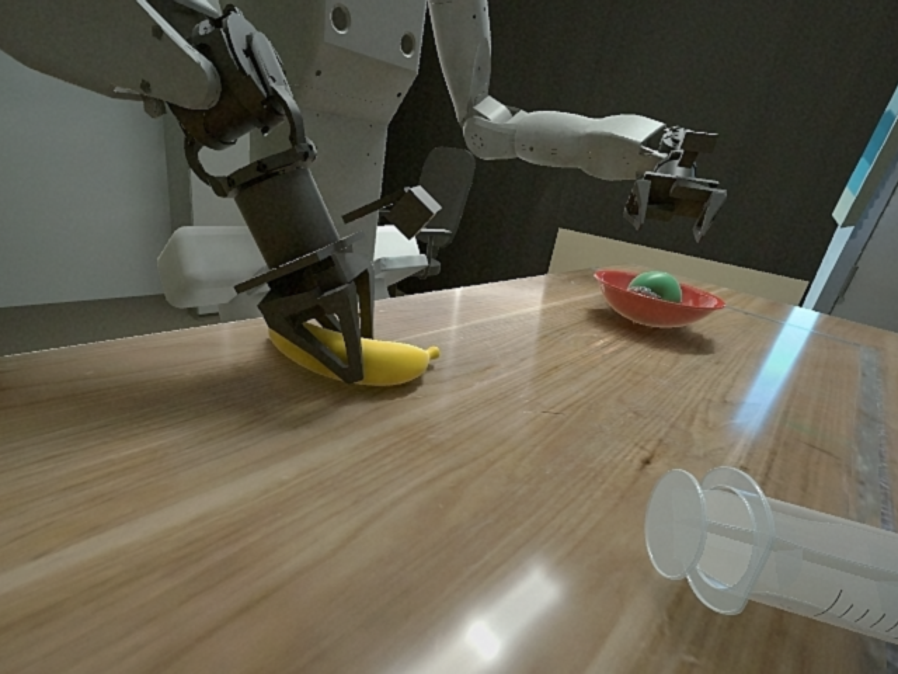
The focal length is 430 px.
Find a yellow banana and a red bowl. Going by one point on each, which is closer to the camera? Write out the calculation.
Yellow banana: pixel (383, 357), depth ≈ 33.1 cm
Red bowl: pixel (636, 312), depth ≈ 56.2 cm
Comparison: 33.1 < 56.2
Closer: yellow banana
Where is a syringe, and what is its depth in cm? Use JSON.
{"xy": [870, 565], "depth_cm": 17.9}
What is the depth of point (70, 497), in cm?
21.2
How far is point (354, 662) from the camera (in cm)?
16.2
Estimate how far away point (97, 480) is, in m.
0.22
